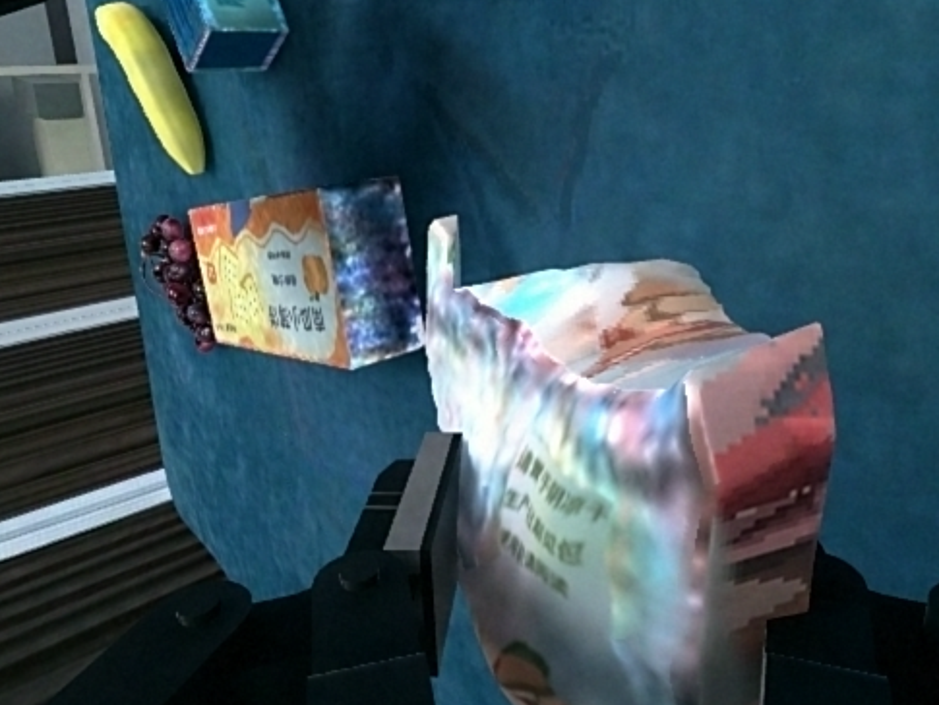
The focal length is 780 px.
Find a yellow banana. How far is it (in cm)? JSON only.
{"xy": [171, 105], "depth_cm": 60.1}
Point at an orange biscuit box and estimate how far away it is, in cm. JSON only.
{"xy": [279, 264], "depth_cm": 45.5}
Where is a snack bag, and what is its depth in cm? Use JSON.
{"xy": [632, 374], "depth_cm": 10.9}
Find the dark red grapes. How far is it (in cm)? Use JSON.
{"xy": [182, 254], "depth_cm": 65.3}
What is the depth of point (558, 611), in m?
0.106
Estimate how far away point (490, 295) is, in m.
0.145
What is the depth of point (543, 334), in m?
0.132
